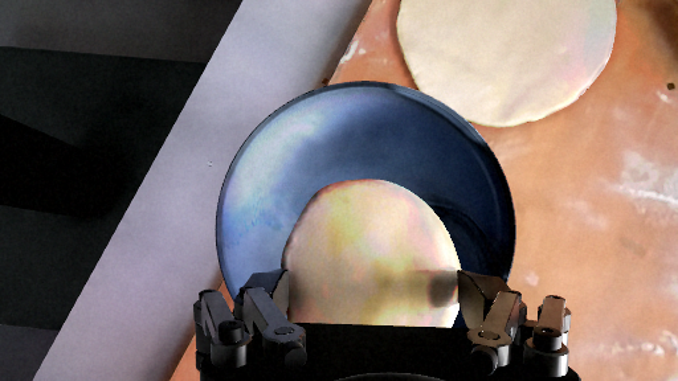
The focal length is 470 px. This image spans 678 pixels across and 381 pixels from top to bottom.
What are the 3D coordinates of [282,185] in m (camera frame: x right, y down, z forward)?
(-0.041, -0.003, 0.344)

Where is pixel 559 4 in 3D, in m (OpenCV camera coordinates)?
(0.174, -0.147, 0.374)

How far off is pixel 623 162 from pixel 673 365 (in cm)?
14.9

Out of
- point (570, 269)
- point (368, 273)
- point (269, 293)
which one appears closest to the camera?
point (269, 293)

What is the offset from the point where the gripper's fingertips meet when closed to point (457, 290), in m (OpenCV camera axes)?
(0.037, 0.005, -0.021)

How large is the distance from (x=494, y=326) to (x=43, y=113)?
107.9 centimetres

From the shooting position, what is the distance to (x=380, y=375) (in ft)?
0.293

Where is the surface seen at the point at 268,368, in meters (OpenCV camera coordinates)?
(-0.017, 0.043, 0.115)

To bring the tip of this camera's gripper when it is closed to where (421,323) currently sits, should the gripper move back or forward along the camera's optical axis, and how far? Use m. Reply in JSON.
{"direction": "back", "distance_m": 0.028}

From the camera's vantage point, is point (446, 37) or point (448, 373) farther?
point (446, 37)

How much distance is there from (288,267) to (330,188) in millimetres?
41

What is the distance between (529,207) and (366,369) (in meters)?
0.277

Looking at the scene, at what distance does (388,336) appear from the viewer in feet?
0.437

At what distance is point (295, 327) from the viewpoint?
12.4 cm

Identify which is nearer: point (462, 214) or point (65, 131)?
point (462, 214)

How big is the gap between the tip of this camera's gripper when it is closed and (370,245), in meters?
0.029

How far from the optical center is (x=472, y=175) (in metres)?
0.298

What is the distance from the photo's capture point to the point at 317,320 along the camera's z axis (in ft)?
0.673

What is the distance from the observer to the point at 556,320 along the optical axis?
0.422 feet

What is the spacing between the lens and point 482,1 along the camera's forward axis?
376 mm

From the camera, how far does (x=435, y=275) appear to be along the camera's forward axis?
8.16 inches

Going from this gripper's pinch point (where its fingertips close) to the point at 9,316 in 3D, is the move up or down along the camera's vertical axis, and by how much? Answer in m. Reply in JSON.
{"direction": "down", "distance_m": 0.202}

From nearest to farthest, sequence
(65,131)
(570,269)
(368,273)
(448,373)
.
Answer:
(448,373)
(368,273)
(570,269)
(65,131)

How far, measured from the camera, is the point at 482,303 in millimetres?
169

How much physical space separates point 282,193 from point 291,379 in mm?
242
